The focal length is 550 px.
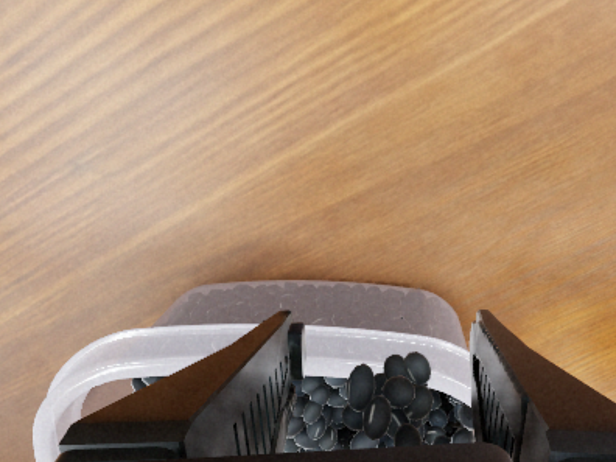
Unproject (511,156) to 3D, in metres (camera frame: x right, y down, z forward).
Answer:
(0.082, -0.030, 0.210)

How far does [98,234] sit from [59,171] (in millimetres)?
31

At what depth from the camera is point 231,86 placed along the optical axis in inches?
8.62

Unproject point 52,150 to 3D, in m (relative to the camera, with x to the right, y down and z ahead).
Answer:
(-0.102, -0.035, 0.245)

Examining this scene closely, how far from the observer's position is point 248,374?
0.126 m

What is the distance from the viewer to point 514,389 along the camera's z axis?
0.105 meters

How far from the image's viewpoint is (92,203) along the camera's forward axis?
25.3 cm

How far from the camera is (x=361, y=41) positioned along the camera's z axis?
0.201m

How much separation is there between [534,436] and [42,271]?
23.7 centimetres

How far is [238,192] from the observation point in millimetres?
239

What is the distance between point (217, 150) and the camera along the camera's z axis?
0.232 meters

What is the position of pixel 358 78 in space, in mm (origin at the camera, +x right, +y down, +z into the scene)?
(20, -60, 208)

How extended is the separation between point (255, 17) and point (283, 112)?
37 mm

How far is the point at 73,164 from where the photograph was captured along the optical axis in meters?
0.246

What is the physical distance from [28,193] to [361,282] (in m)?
0.145

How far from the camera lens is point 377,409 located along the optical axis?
0.493ft
